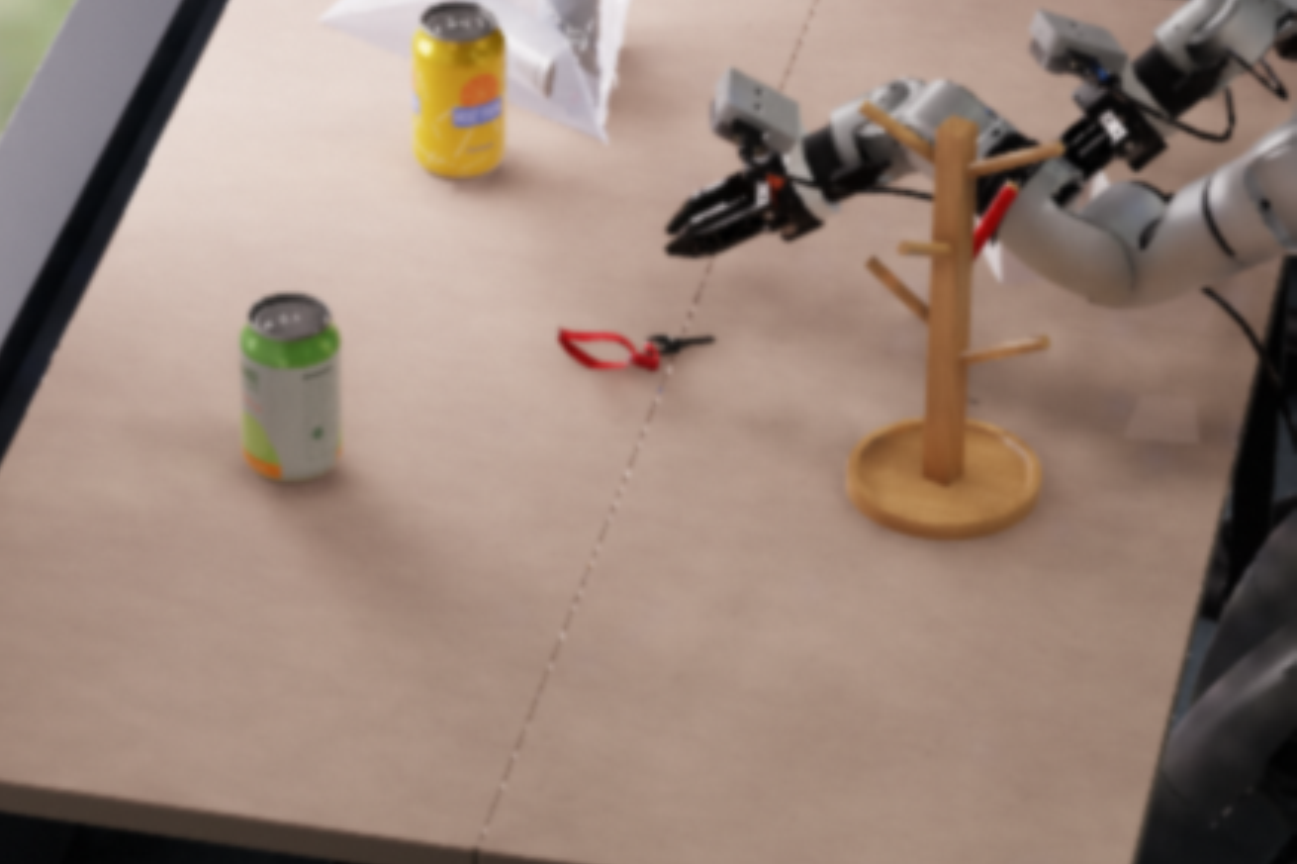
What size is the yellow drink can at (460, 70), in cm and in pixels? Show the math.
True size ~ 12.6 cm
Edges: (460, 0), (460, 181)
Apparent size = 181 - 0 = 181 px
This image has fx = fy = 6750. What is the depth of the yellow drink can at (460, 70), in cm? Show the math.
Depth = focal length * true size / apparent size = 6750 * 12.6 / 181 = 469.9 cm
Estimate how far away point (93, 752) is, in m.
4.146
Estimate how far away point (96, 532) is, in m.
4.348
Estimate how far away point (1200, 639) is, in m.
5.597
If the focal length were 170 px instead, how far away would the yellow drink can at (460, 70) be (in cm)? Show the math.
Depth = focal length * true size / apparent size = 170 * 12.6 / 181 = 11.8 cm
